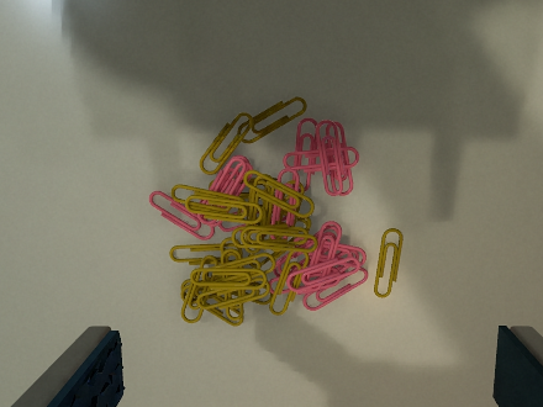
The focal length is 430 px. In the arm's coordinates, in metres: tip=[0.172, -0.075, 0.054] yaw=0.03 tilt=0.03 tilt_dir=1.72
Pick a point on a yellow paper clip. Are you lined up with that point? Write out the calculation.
Yellow paper clip: pixel (395, 265)
Going straight down, the gripper lands at: (308, 275)
Gap right in the image ≈ 0.035 m
Gap up in the image ≈ 0.002 m
Image right, in the arm's axes = (cos(yaw), sin(yaw)) = (cos(0.03), sin(0.03)) = (1.000, 0.030)
Image up, in the arm's axes = (-sin(yaw), cos(yaw)) = (-0.030, 1.000)
Move = gap right · image right + gap up · image up = 0.035 · (1.000, 0.030) + 0.002 · (-0.030, 1.000) = (0.035, 0.003) m
New position = tip + move = (0.172, -0.075) + (0.035, 0.003) = (0.207, -0.072) m
Distance to move = √(0.035² + 0.003²) = 0.035 m
Lined up (within 0.02 m)? 0.035 ≥ 0.02, so no
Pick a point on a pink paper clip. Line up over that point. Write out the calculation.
Pink paper clip: pixel (221, 175)
Going straight down, the gripper lands at: (308, 275)
Gap right in the image ≈ -0.033 m
Gap up in the image ≈ 0.040 m
Image right, in the arm's axes = (cos(yaw), sin(yaw)) = (cos(0.03), sin(0.03)) = (1.000, 0.030)
Image up, in the arm's axes = (-sin(yaw), cos(yaw)) = (-0.030, 1.000)
Move = gap right · image right + gap up · image up = -0.033 · (1.000, 0.030) + 0.040 · (-0.030, 1.000) = (-0.034, 0.039) m
New position = tip + move = (0.172, -0.075) + (-0.034, 0.039) = (0.138, -0.036) m
Distance to move = √((-0.034)² + 0.039²) = 0.052 m
Lined up already (within 0.02 m)? 0.052 ≥ 0.02, so no
